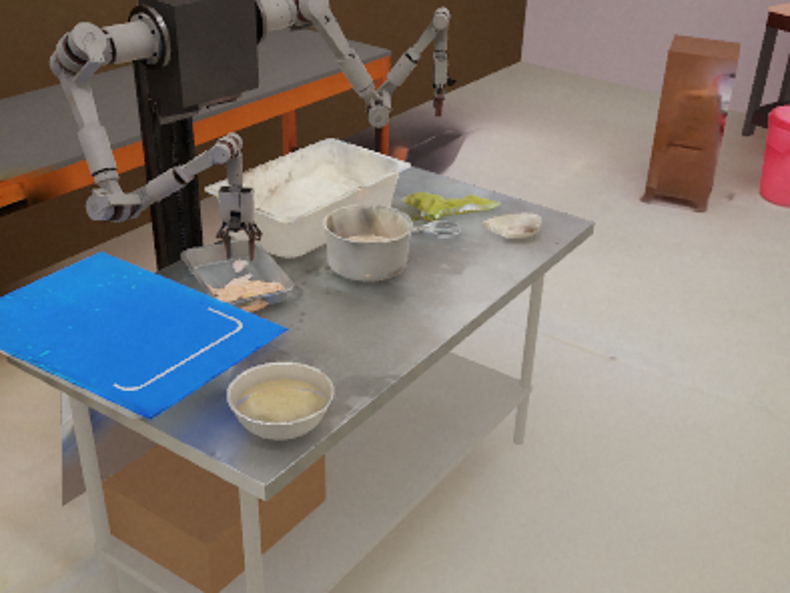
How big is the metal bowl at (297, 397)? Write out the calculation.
Real size ≈ 21.2 cm
Edges: (226, 401), (330, 401)
Size in the image = 330 - 226 = 104 px
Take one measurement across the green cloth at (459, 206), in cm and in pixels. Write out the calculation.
Real size ≈ 27.3 cm
Edges: (411, 206), (498, 206)
Size in the image = 498 - 411 = 87 px
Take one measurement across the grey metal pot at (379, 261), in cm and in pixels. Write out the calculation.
Real size ≈ 21.6 cm
Edges: (326, 242), (409, 242)
Size in the image = 409 - 326 = 83 px
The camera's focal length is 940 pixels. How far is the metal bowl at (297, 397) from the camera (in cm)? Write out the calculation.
Distance from the camera = focal length × real size / size in the image = 940 × 21.2 / 104 = 191.6 cm
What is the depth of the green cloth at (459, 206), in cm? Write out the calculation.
Distance from the camera = focal length × real size / size in the image = 940 × 27.3 / 87 = 295.0 cm
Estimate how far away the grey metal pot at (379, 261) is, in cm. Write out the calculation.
Distance from the camera = focal length × real size / size in the image = 940 × 21.6 / 83 = 244.6 cm
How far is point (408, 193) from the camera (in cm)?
300.6
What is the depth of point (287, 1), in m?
2.79
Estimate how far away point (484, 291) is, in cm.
249.1
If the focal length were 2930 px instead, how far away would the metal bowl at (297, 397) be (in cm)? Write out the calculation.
Distance from the camera = focal length × real size / size in the image = 2930 × 21.2 / 104 = 597.3 cm
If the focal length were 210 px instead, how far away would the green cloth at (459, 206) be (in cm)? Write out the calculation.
Distance from the camera = focal length × real size / size in the image = 210 × 27.3 / 87 = 65.9 cm
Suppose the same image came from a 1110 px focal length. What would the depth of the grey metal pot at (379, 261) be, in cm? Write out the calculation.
Distance from the camera = focal length × real size / size in the image = 1110 × 21.6 / 83 = 288.9 cm
